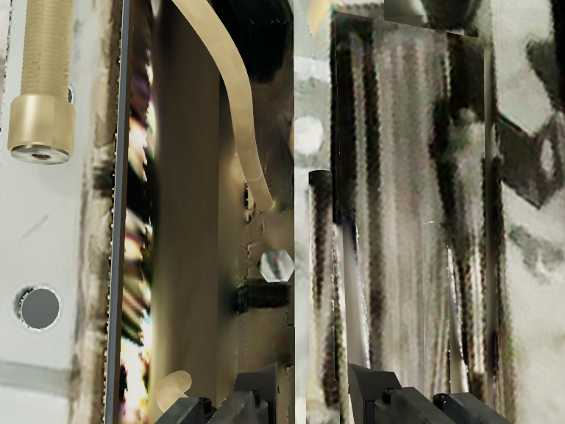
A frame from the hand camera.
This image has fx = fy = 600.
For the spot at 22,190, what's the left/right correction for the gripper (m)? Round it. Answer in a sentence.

Relative to the jaws, the side-to-side position of the spot at 22,190 is 0.11 meters to the left.

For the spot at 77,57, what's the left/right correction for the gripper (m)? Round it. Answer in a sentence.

Relative to the jaws, the side-to-side position of the spot at 77,57 is 0.09 meters to the left.

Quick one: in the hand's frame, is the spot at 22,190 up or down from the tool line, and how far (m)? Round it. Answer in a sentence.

The up/down offset of the spot at 22,190 from the tool axis, in gripper coordinates, is 0.07 meters up.

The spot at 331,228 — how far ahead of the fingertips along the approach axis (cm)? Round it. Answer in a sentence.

Along where the gripper points, the separation between its tips and the spot at 331,228 is 7 centimeters.

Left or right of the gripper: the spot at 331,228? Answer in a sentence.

For alignment with the spot at 331,228, the direction of travel is right.

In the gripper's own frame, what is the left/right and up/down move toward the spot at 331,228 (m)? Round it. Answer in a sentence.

The sideways and vertical offset from the gripper's axis to the spot at 331,228 is 0.01 meters to the right and 0.05 meters up.

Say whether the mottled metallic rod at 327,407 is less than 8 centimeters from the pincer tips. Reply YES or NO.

YES

